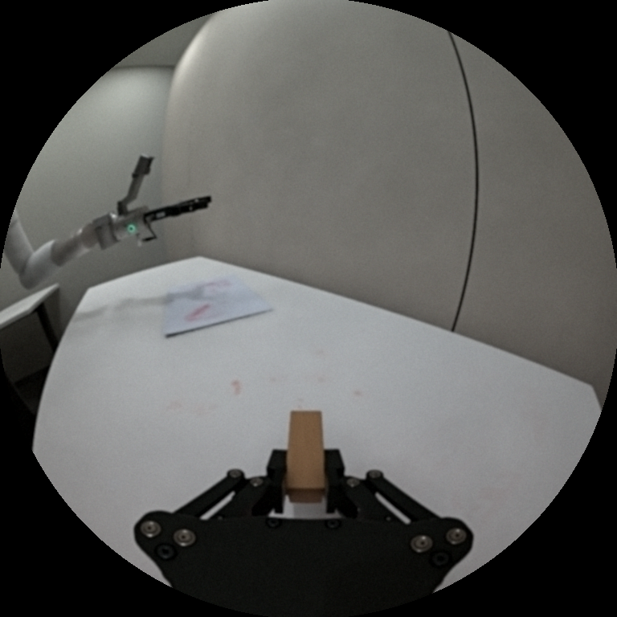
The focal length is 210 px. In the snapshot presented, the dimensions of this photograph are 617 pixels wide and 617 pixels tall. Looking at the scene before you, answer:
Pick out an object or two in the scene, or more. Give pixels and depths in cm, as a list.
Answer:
- wooden block (308, 426): 9.6 cm

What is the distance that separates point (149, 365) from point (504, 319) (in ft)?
1.757

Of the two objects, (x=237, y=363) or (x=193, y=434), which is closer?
(x=193, y=434)

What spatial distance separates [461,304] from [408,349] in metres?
0.139

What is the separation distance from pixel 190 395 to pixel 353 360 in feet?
0.636

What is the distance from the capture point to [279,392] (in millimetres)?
206

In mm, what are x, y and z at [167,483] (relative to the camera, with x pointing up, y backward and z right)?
(-135, -100, -109)

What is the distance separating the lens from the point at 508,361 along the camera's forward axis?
0.713ft

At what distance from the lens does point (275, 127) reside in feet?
1.376

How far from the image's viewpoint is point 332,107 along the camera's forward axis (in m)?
0.308

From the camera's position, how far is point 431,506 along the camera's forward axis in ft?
0.286

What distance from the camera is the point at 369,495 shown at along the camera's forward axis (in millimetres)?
52

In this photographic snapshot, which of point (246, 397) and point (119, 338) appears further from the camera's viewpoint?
point (119, 338)

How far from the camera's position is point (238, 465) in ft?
0.422

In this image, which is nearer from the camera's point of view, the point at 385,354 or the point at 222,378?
the point at 222,378

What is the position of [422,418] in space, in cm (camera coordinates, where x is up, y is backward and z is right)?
(-10.5, -16.5, 10.9)

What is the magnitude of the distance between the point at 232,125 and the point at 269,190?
362mm

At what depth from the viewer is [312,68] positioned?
0.279m
